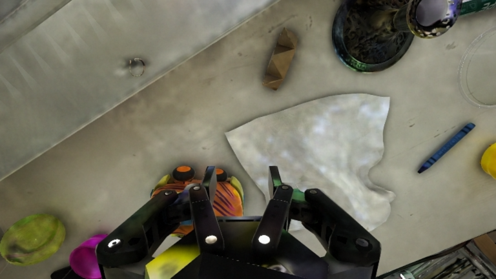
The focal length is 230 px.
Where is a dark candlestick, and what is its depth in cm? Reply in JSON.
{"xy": [425, 16], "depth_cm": 19.3}
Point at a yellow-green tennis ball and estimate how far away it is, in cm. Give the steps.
Location: (22, 239)
Endpoints: (22, 219), (43, 261)
Size in the image = √((43 − 22)² + (261 − 219)²) = 47 px
Actual size ≈ 6.1 cm
Depth = focal length × actual size ÷ size in the image = 230 × 6.1 ÷ 47 = 29.9 cm
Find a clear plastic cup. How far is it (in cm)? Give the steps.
Location: (477, 65)
Endpoints: (476, 37), (476, 107)
Size in the image = 107 − 37 = 70 px
Actual size ≈ 8.1 cm
Depth = focal length × actual size ÷ size in the image = 230 × 8.1 ÷ 70 = 26.6 cm
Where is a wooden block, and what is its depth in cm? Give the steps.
Location: (285, 54)
Endpoints: (272, 55), (290, 63)
Size in the image = √((290 − 272)² + (63 − 55)²) = 20 px
Actual size ≈ 2.2 cm
Depth = focal length × actual size ÷ size in the image = 230 × 2.2 ÷ 20 = 25.3 cm
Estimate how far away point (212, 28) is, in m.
0.19
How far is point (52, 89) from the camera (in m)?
0.21
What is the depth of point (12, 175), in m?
0.31
